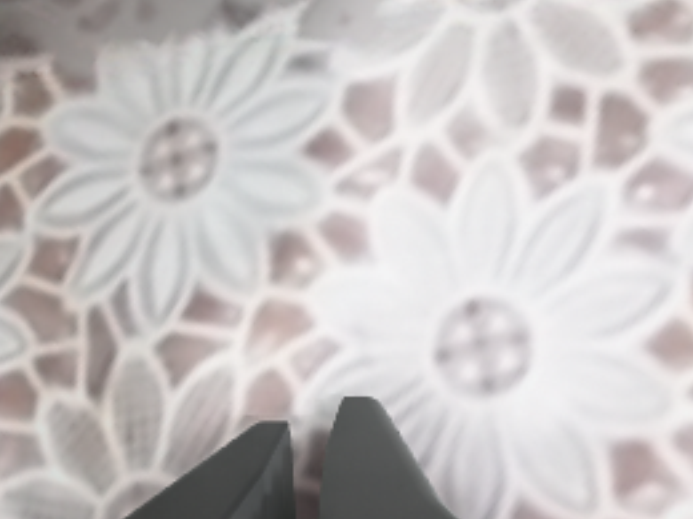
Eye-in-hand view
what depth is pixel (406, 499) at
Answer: About 2.9 in from the camera.
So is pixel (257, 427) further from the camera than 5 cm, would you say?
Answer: yes
